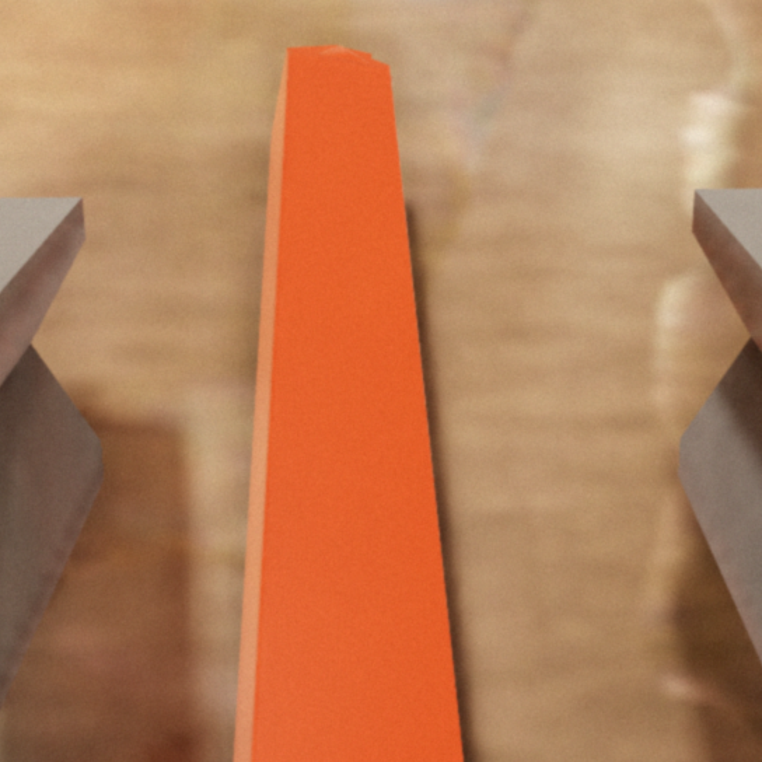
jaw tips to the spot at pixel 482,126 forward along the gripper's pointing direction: 1.8 in
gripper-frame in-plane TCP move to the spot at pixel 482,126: Right: 0.4 in; up: 0.3 in
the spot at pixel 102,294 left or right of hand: Left
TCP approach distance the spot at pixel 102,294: 1.1 in
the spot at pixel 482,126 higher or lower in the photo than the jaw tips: Higher
